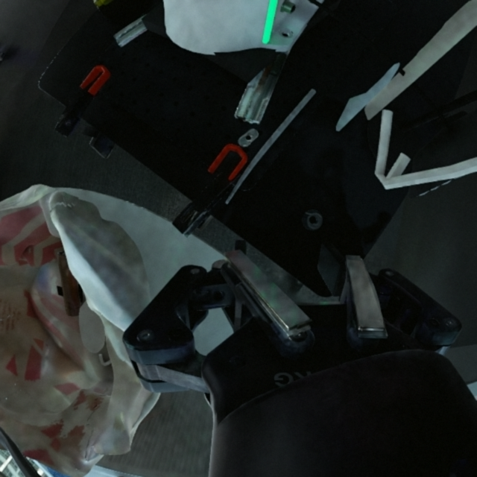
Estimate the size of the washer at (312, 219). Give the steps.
Physical size ≈ 2.4 cm
Opposite edges: (312, 209), (312, 230)
Size in the image = 230 - 209 = 21 px
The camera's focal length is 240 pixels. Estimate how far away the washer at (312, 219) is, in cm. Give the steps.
Distance from the camera = focal length × physical size / size in the image = 240 × 2.4 / 21 = 27.4 cm
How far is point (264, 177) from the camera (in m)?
0.270
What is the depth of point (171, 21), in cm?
17.2
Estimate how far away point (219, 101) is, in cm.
23.8
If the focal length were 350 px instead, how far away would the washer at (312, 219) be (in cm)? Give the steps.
Distance from the camera = focal length × physical size / size in the image = 350 × 2.4 / 21 = 40.0 cm
